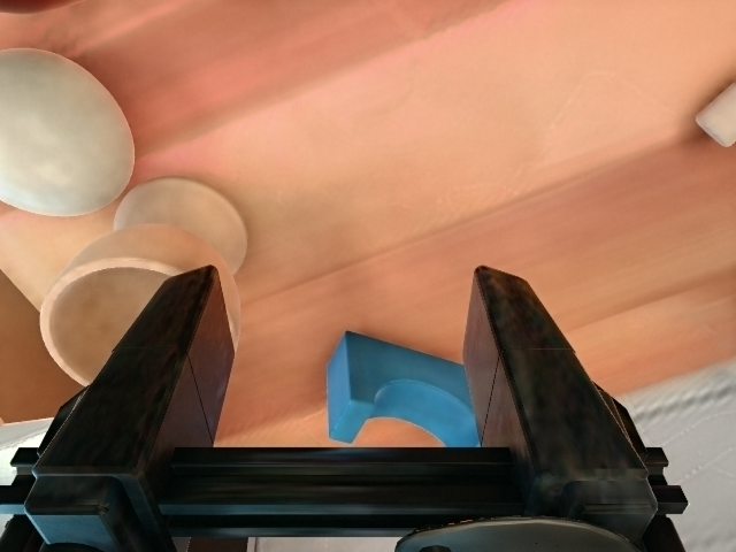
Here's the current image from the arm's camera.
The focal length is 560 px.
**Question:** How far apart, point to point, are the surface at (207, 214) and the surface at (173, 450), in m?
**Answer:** 0.092 m

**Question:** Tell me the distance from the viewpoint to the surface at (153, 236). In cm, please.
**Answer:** 13.4 cm

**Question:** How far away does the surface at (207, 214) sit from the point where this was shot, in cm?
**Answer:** 16.4 cm

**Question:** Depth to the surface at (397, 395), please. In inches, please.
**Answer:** 7.9 in

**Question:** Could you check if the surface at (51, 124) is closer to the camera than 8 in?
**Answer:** Yep

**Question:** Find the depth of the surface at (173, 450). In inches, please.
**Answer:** 3.4 in

